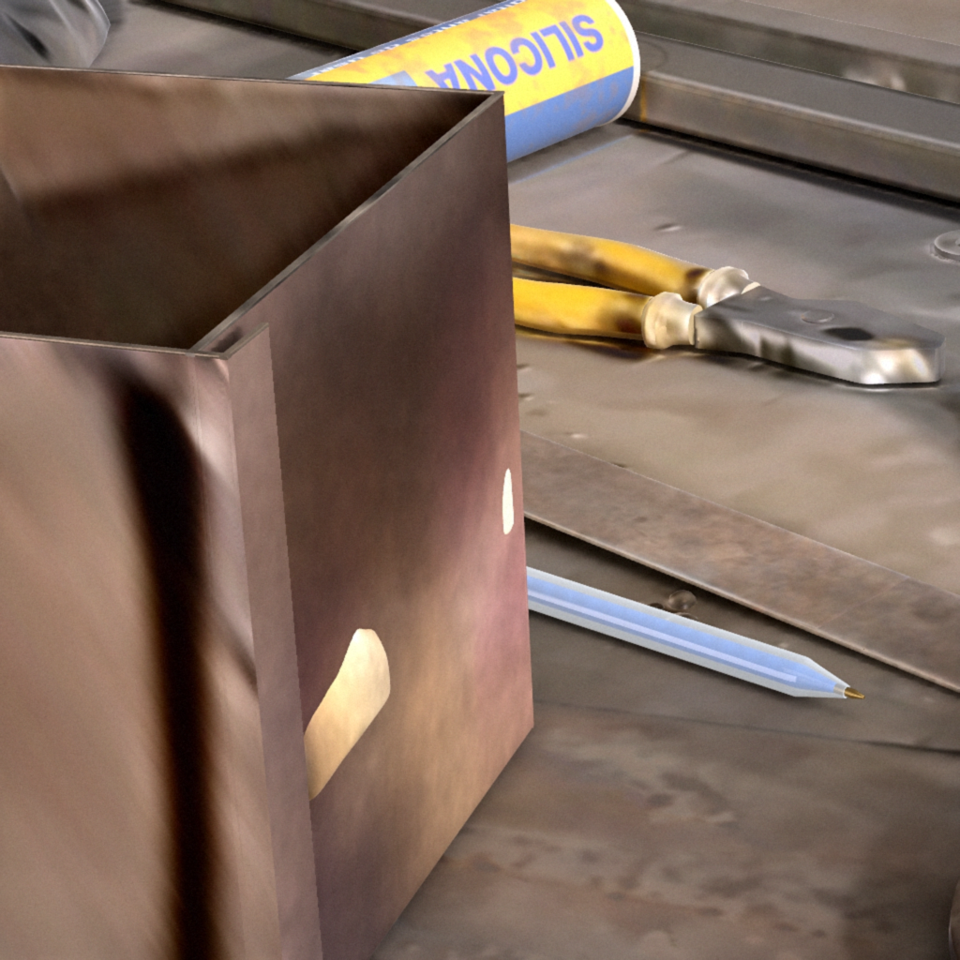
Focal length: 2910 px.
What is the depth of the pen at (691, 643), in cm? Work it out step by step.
True span ≈ 1.0 cm
Opposite edges: (686, 660), (699, 621)
Apparent span = √((699 − 686)² + (660 − 621)²) = 41 px
Depth = focal length × true span ÷ apparent span = 2910 × 1.0 ÷ 41 = 71.0 cm
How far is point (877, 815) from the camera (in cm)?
65.0
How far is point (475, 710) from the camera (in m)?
0.652
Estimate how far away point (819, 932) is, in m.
0.608
